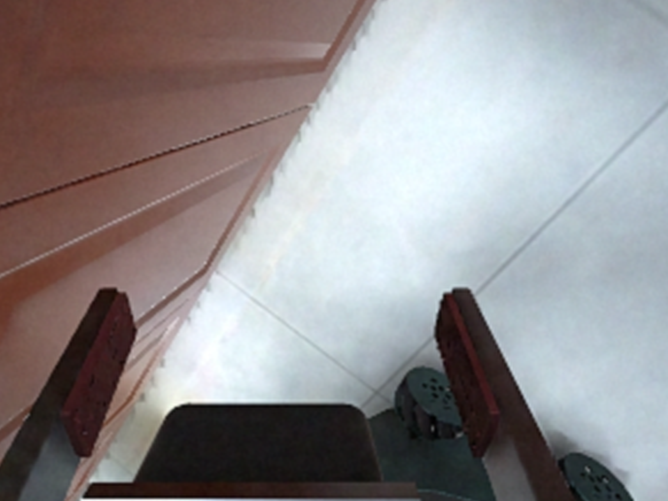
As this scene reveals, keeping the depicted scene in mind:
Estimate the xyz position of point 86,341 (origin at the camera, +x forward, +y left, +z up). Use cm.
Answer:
(11.1, 6.2, -2.2)

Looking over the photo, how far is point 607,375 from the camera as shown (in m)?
0.900

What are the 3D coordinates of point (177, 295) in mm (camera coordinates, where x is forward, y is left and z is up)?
(765, 267, -71)

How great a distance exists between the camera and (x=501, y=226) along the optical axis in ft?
2.773

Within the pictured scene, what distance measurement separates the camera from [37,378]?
1.454ft

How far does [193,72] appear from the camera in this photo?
34.6 cm

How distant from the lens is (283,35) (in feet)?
1.448

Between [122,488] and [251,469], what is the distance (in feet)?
0.036

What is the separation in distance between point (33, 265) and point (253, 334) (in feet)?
2.549

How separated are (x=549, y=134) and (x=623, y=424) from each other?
0.558 m

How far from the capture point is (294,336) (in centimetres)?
104.6

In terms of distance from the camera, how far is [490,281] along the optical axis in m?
0.887

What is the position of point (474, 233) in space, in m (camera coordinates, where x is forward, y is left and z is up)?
(0.861, -0.236, 0.034)

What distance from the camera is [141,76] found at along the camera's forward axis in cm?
28.8

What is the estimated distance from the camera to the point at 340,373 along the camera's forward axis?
1.051 m
